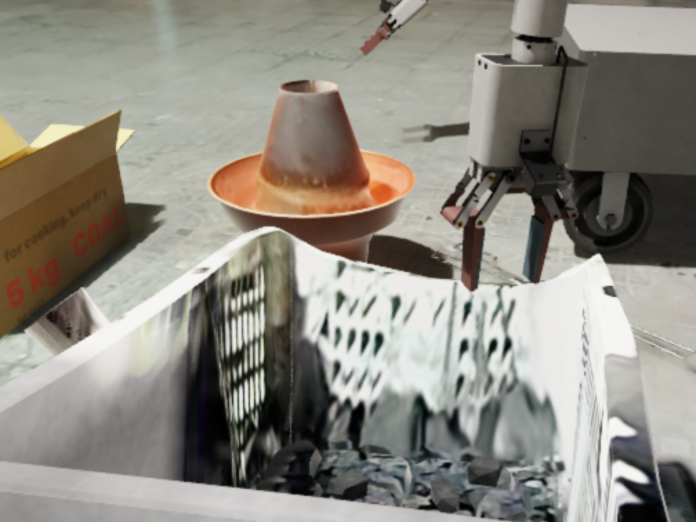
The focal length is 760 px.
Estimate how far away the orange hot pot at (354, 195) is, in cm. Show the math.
Actual span ≈ 21.7 cm
Edges: (266, 140), (380, 229)
Apparent span = √((380 − 266)² + (229 − 140)²) = 145 px
Distance from the camera = focal length × actual span / apparent span = 760 × 21.7 / 145 = 113.7 cm
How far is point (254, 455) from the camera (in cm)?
76.5
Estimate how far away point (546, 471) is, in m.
0.794
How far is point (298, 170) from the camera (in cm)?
111.4
